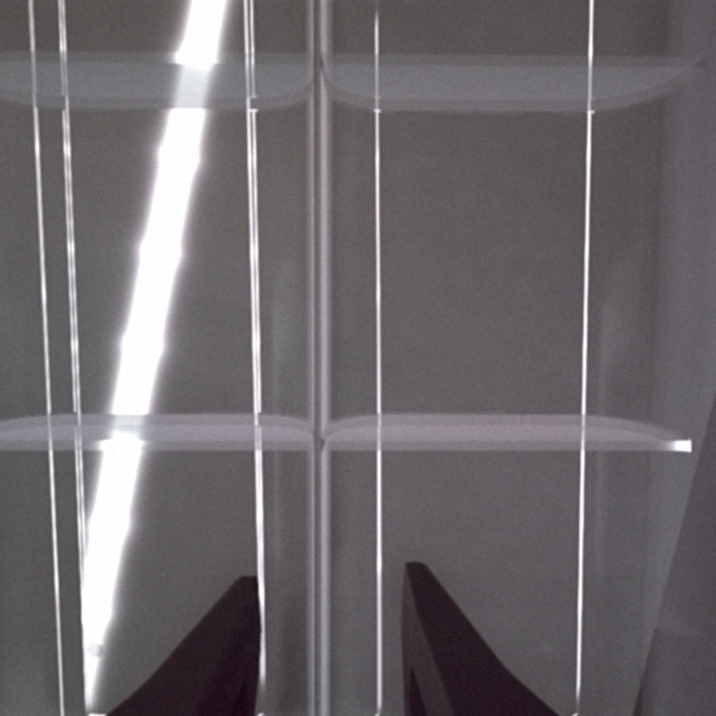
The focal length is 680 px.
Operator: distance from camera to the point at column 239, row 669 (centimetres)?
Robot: 8.9cm.
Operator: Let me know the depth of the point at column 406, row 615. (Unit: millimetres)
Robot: 100mm.
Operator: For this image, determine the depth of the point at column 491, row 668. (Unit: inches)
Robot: 2.8in.
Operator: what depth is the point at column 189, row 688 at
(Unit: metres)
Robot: 0.072m.
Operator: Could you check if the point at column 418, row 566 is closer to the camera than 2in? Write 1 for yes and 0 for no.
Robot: 0
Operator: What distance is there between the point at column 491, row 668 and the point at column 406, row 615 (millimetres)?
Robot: 29mm.
